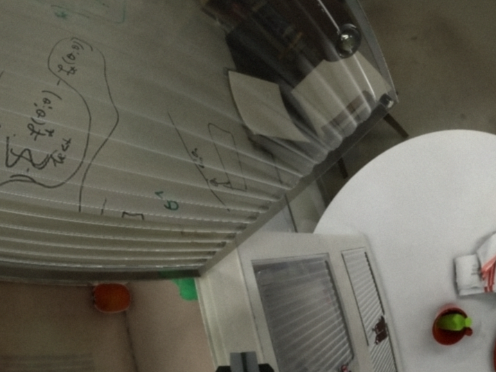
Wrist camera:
**What lateral correction lines the TCP up with the tomato near 120,294?
(1) 0.18 metres to the left
(2) 0.18 metres to the right**
1

**How far left or right of the fingertips is point 184,296?
(1) 0.05 metres to the right
(2) 0.05 metres to the left**
2

**Range to point 7,299?
(1) 0.54 metres
(2) 0.25 metres**
2

